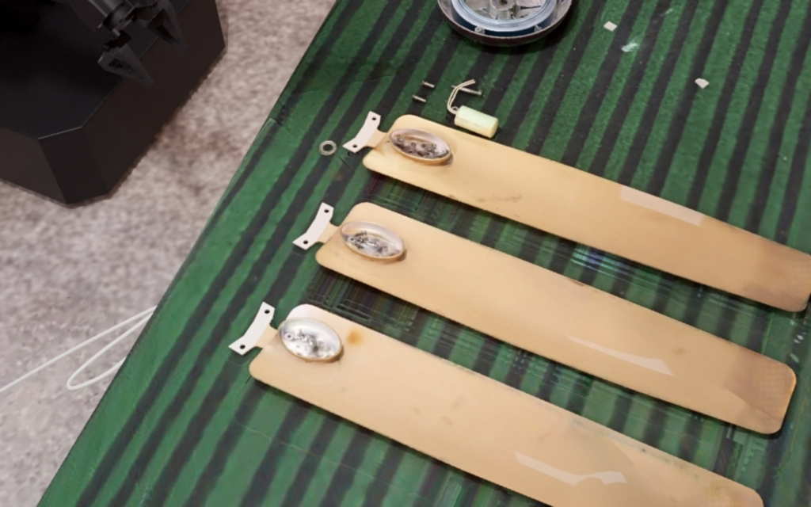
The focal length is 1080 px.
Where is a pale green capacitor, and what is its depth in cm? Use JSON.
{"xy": [489, 123], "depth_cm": 144.7}
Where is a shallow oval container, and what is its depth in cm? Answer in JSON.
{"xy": [392, 245], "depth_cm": 135.8}
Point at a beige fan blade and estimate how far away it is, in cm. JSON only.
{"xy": [604, 224], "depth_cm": 136.9}
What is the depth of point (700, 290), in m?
1.316
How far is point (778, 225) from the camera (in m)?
1.369
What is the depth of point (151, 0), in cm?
167.0
